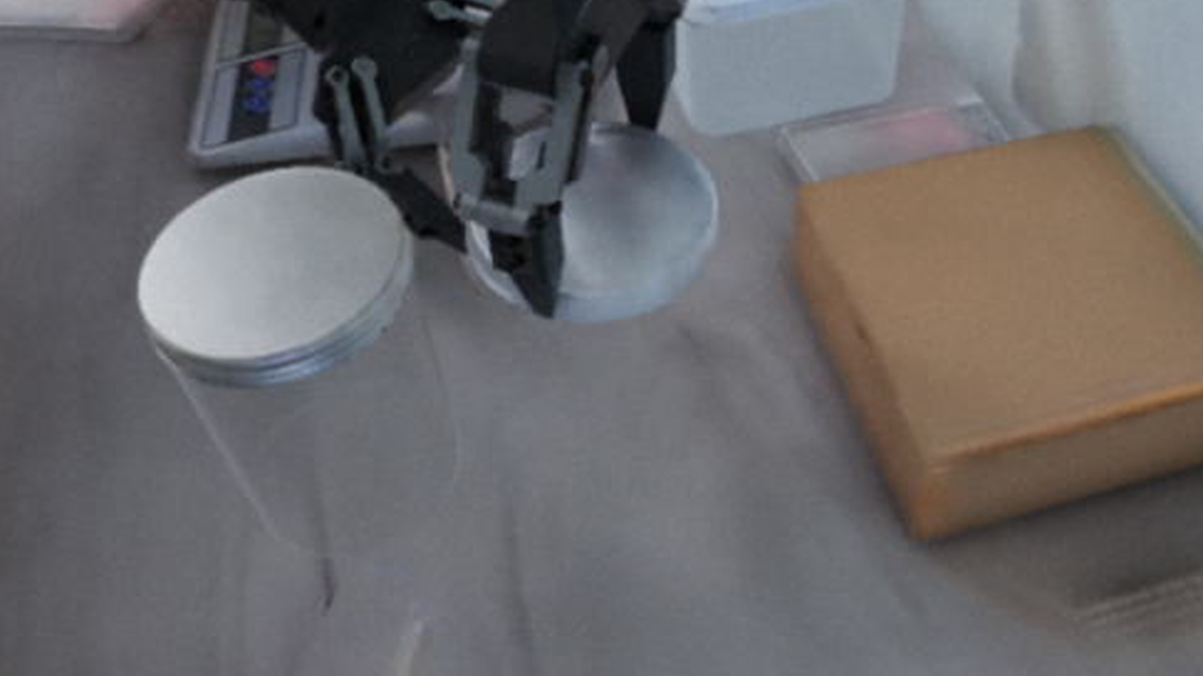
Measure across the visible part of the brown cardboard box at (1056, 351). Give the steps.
Physical size ≈ 16.6 cm
Opposite edges: (998, 144), (1097, 492)
Size in the image = √((1097 − 998)² + (492 − 144)²) = 362 px
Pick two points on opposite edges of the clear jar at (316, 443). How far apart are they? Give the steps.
Physical size ≈ 8.5 cm
Opposite edges: (234, 472), (448, 398)
Size in the image = √((448 − 234)² + (472 − 398)²) = 226 px
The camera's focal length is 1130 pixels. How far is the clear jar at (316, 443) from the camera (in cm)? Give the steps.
Distance = focal length × physical size / size in the image = 1130 × 8.5 / 226 = 42.5 cm
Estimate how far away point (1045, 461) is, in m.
0.444
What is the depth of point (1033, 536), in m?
0.467
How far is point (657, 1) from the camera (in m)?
0.394
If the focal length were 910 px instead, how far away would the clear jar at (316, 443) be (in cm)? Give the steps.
Distance = focal length × physical size / size in the image = 910 × 8.5 / 226 = 34.2 cm
